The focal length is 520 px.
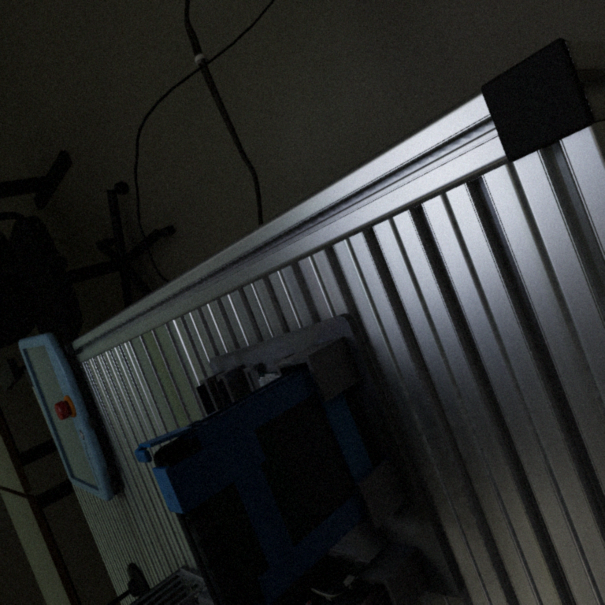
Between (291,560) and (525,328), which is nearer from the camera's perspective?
(525,328)

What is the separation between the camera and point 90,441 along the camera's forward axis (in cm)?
84.0

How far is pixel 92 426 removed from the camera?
0.84 metres

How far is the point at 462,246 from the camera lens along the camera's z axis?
0.962 ft

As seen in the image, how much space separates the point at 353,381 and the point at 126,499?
0.69 metres

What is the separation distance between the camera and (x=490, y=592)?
356 mm

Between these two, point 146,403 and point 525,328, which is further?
point 146,403

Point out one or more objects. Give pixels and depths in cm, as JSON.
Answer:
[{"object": "teach pendant", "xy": [70, 391], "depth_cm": 83.0}]

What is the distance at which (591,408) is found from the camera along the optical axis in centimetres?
26.7

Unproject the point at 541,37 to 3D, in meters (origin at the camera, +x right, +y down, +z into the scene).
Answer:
(0.435, -0.482, 0.950)

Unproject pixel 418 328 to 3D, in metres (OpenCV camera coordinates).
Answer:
(0.074, 0.017, 0.332)

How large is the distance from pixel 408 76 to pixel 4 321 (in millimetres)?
1436

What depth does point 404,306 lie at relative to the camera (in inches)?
13.18

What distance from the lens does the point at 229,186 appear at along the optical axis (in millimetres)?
1745

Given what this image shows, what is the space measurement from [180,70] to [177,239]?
63.1 centimetres

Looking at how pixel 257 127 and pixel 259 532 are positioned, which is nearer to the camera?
pixel 259 532

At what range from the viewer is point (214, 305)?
500 mm

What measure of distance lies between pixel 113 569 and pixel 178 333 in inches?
32.26
